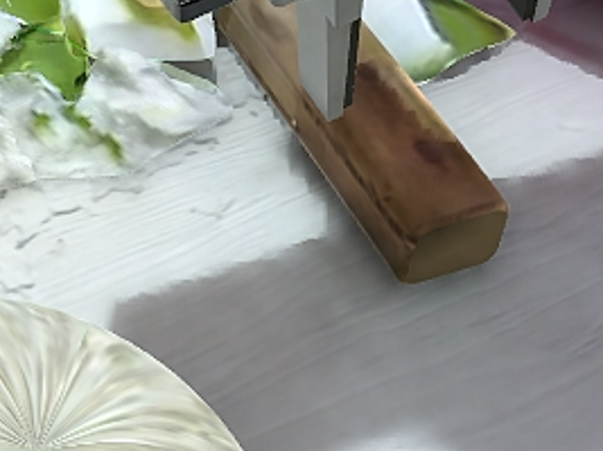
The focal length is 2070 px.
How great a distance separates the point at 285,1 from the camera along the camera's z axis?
1.328 ft

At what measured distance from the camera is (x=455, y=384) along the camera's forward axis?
20.05 inches

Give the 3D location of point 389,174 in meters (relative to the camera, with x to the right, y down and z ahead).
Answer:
(0.022, -0.013, 0.525)

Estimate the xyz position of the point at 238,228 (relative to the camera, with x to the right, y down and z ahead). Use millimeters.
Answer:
(-16, 1, 536)

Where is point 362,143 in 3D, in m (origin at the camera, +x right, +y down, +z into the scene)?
(0.016, -0.021, 0.533)

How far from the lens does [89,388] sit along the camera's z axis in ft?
1.26

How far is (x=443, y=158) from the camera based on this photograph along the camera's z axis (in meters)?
0.53

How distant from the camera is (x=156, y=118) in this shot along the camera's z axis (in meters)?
0.55

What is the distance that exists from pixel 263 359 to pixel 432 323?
0.05 m

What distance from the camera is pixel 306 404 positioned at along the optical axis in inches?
19.57

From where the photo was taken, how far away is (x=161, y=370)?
1.326ft

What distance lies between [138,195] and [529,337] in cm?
10.8

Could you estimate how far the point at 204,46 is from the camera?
1.819 feet

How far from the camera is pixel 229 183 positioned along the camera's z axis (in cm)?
54.7
